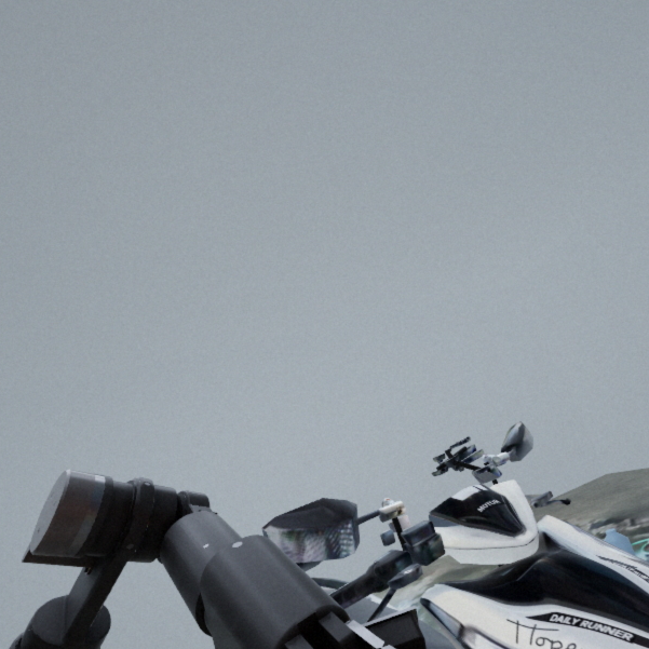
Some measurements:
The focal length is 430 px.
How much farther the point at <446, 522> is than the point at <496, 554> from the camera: 10 centimetres.
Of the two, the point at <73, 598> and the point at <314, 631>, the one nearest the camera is the point at <314, 631>.
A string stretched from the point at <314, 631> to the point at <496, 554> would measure 54 centimetres.
